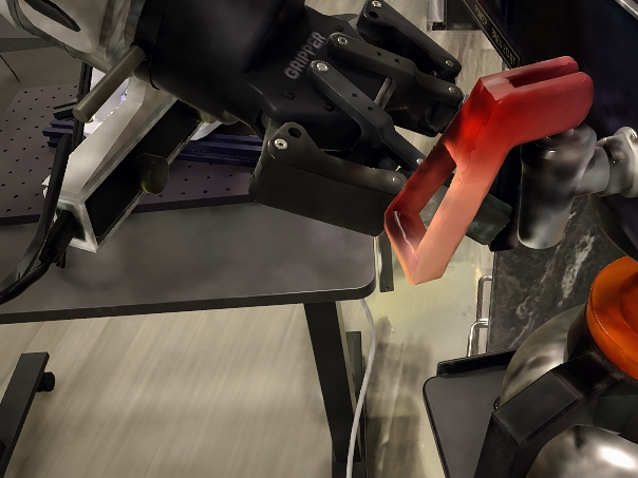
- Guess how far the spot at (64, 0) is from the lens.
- approx. 22.9 cm
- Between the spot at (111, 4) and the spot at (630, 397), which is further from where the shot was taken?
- the spot at (630, 397)
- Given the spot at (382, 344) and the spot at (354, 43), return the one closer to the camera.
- the spot at (354, 43)
